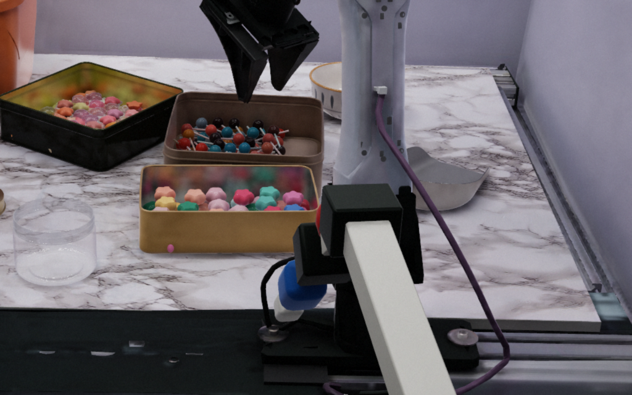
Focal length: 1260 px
how far apart pixel (110, 141) and the clear round jar located at (46, 242)
Measure in m. Reply in plain English.
=> roughly 0.28 metres
Which is the more distant of the clear round jar located at (46, 242) and pixel (110, 141)? Reply in plain English.
=> That's pixel (110, 141).
Guess how far pixel (83, 363) is from the lens. Measure in m. Reply in plain English.
=> Maybe 1.13 metres.
